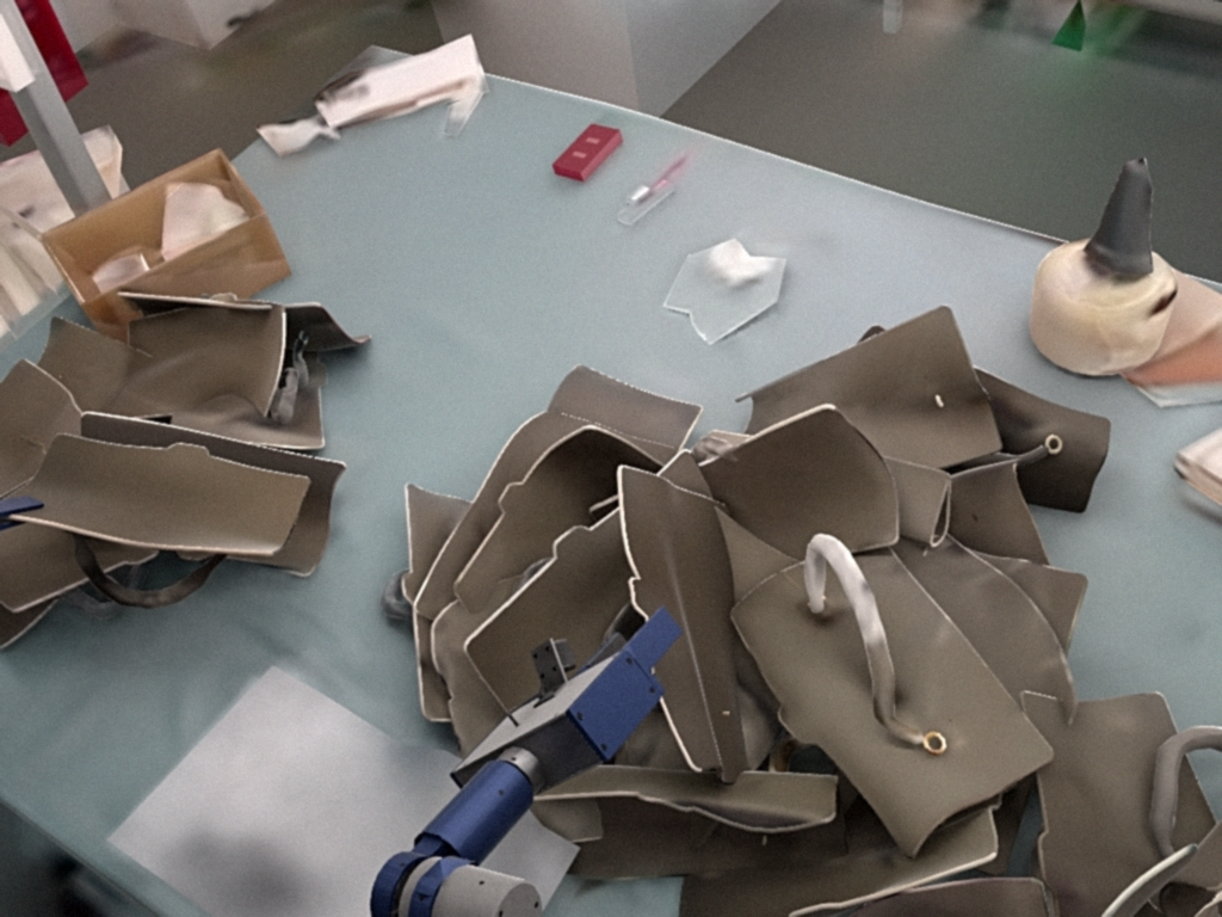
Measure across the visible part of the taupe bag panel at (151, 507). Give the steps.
Physical span: about 17.8 cm
Endpoints: (123, 605), (169, 446)
Span in the image = sqrt((169 - 123)^2 + (605 - 446)^2) = 166 px
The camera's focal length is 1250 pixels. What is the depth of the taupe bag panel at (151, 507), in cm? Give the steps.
Depth = focal length * physical span / span in the image = 1250 * 17.8 / 166 = 134.0 cm
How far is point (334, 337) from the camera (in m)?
1.51
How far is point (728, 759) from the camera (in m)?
1.06
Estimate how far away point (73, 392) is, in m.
1.52
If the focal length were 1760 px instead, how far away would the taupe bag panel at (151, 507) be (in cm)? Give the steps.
Depth = focal length * physical span / span in the image = 1760 * 17.8 / 166 = 188.7 cm
